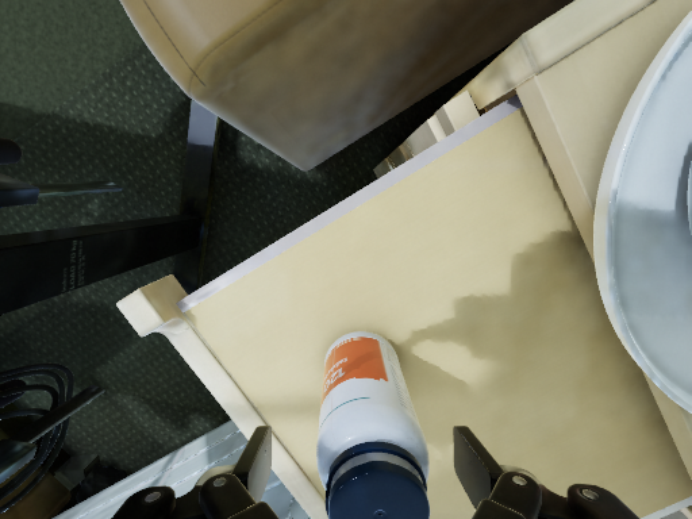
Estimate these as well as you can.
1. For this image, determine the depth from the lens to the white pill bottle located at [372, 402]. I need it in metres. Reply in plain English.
Measured from the camera, the white pill bottle located at [372, 402] is 0.139 meters away.
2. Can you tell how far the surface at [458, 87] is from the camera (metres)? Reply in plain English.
Looking through the camera, the surface at [458, 87] is about 0.824 meters away.
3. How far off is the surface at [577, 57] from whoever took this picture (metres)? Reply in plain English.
The estimated depth of the surface at [577, 57] from the camera is 0.144 meters.
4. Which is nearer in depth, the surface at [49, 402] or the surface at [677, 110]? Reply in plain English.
Looking at the surface at [49, 402] and the surface at [677, 110], the camera sits closer to the surface at [677, 110].
